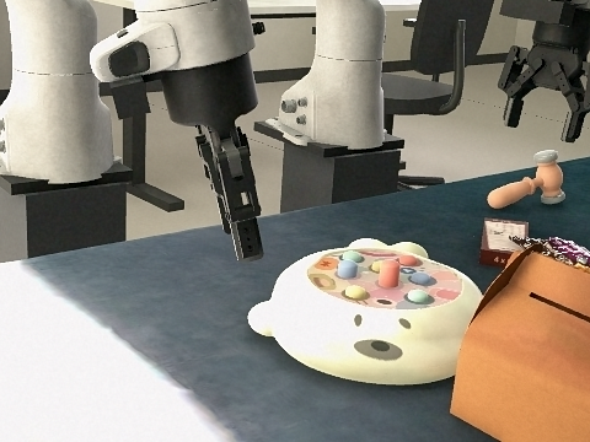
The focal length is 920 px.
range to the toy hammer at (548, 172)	1.3 m.
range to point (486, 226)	1.1 m.
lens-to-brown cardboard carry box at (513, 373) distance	0.7 m.
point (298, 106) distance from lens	1.5 m.
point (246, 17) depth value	0.7 m.
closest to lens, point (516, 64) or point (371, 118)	Point (516, 64).
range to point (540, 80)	1.2 m.
